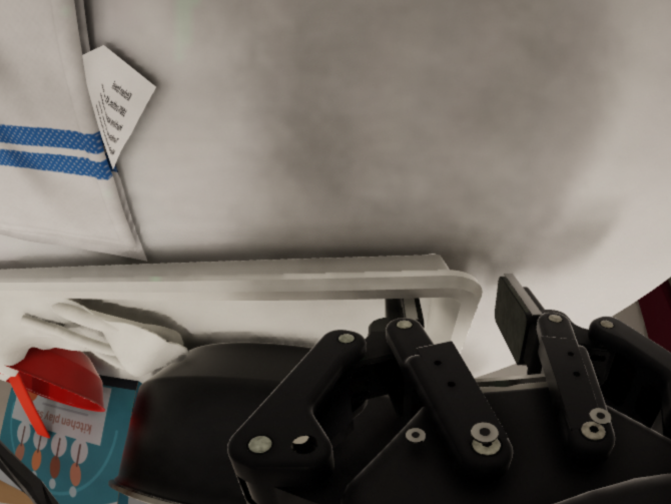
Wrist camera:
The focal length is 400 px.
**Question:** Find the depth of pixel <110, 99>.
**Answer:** 0.103 m.

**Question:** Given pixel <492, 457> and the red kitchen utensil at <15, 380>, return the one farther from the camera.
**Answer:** The red kitchen utensil at <15, 380>.

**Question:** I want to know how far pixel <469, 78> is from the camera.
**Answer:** 0.097 m.

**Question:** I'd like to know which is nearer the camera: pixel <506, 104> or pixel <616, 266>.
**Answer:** Pixel <506, 104>.

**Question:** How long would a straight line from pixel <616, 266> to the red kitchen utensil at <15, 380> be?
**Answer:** 0.496 m.

